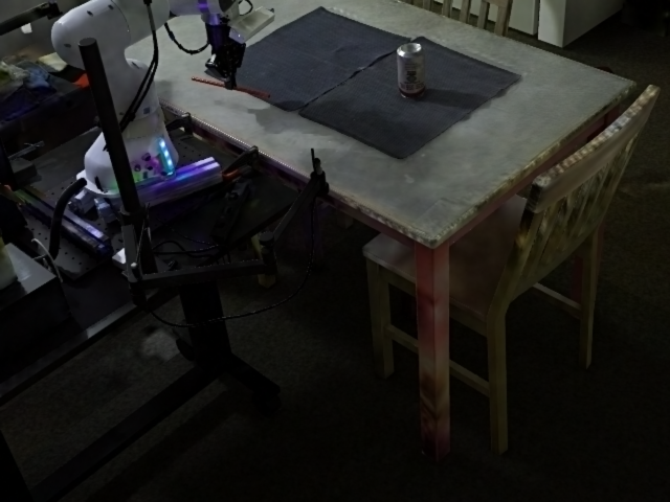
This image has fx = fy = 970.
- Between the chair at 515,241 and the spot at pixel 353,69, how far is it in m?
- Around 0.71 metres.
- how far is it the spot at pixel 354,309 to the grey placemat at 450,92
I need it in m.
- Around 0.81 metres.
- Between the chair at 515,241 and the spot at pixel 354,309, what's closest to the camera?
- The chair at 515,241.
